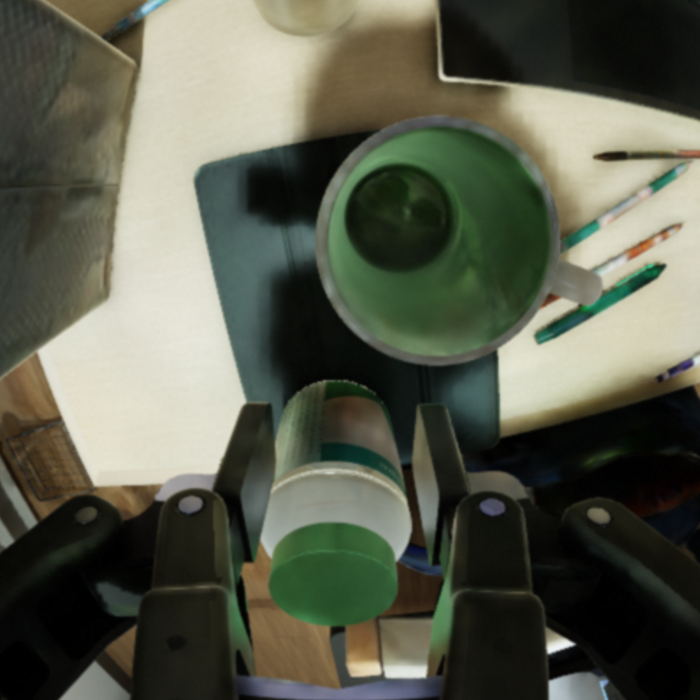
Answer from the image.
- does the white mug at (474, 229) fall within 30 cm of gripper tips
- Yes
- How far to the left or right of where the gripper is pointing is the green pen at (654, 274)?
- 25.3 cm to the right
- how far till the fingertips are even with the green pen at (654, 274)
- 19.2 cm
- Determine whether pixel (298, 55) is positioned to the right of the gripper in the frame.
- No
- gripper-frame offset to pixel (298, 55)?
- 3.0 cm to the left, 15.4 cm up, 20.8 cm forward
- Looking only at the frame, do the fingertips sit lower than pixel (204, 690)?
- No
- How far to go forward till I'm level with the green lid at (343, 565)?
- 2.7 cm
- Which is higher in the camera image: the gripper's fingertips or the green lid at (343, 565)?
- The gripper's fingertips
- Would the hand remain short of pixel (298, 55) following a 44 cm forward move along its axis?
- No
